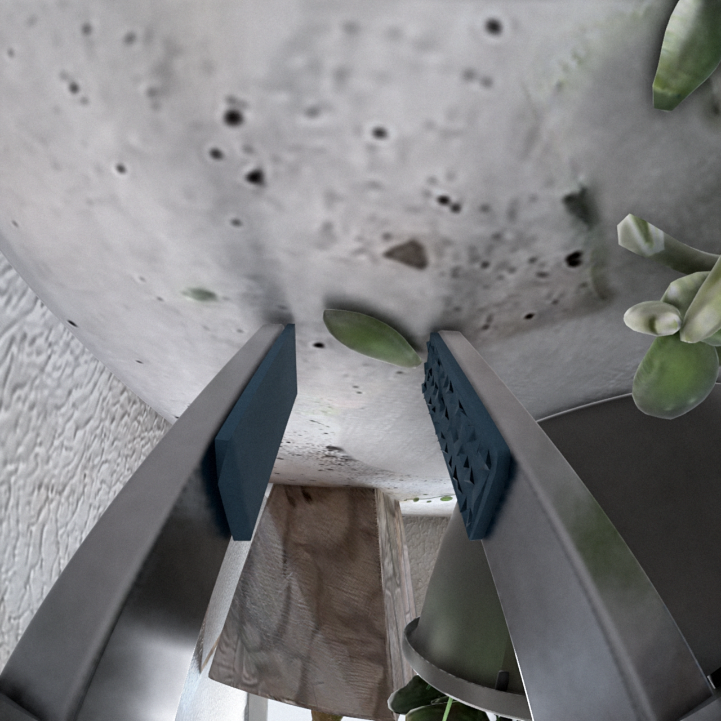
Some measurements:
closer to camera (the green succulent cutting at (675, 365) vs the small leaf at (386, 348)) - the green succulent cutting
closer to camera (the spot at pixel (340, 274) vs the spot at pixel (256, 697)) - the spot at pixel (340, 274)
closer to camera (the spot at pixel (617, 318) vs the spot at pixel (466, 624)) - the spot at pixel (617, 318)
